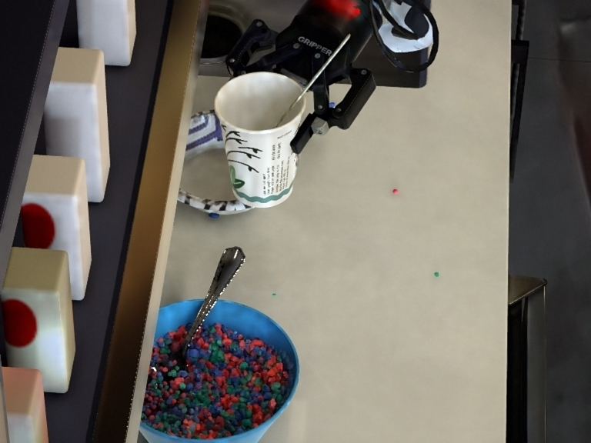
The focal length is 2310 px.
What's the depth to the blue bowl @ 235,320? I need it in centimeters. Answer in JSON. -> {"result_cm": 218}
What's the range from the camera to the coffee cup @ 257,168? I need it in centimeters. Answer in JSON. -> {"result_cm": 223}
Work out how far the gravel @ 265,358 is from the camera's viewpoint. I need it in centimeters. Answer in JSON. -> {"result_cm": 215}
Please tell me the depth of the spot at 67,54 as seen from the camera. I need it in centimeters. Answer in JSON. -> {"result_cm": 140}
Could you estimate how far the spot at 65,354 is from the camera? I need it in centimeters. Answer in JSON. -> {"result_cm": 131}
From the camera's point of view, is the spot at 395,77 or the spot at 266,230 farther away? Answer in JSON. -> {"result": "spot at 395,77"}
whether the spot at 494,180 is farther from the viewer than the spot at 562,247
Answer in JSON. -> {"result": false}
